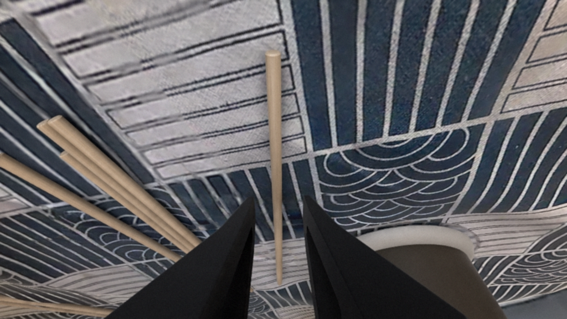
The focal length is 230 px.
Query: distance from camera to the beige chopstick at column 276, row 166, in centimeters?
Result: Looks like 10.4 centimeters.
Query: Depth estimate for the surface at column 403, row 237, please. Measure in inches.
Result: It's 5.8 inches away.
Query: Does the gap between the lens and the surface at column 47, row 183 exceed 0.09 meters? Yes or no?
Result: Yes.
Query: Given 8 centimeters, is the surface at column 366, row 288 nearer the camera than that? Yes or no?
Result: Yes.
